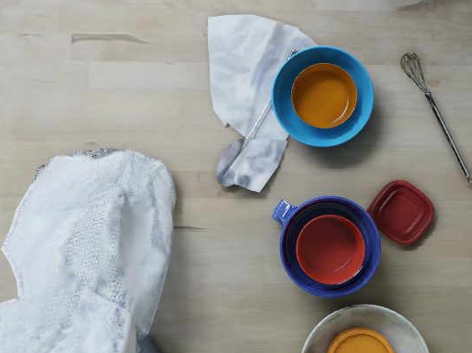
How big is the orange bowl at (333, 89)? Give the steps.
Real size ≈ 7.7 cm
Opposite edges: (291, 95), (357, 95)
Apparent size = 357 - 291 = 66 px
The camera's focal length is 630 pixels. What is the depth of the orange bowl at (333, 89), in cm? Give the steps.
Depth = focal length × real size / apparent size = 630 × 7.7 / 66 = 73.5 cm
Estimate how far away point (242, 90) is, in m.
0.762
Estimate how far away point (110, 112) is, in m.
0.767
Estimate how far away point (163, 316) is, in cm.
74.2
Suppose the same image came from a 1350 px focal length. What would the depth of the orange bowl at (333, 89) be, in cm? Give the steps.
Depth = focal length × real size / apparent size = 1350 × 7.7 / 66 = 157.5 cm
